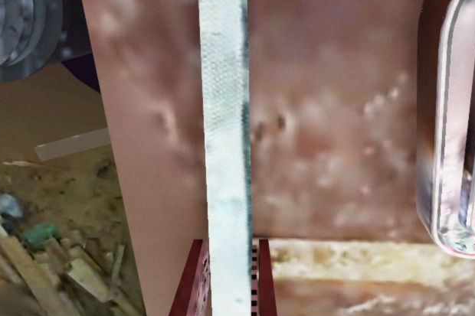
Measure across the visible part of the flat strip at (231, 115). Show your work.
Actual size ~ 1.6 cm
Opposite edges: (203, 116), (249, 115)
Apparent size = sqrt((249 - 203)**2 + (116 - 115)**2) = 46 px
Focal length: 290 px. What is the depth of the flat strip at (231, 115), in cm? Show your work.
Distance = focal length * actual size / apparent size = 290 * 1.6 / 46 = 10.1 cm
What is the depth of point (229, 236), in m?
0.12
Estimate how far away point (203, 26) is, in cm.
8.8
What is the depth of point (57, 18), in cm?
23.7
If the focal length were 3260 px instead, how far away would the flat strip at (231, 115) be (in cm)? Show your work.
Distance = focal length * actual size / apparent size = 3260 * 1.6 / 46 = 113.4 cm
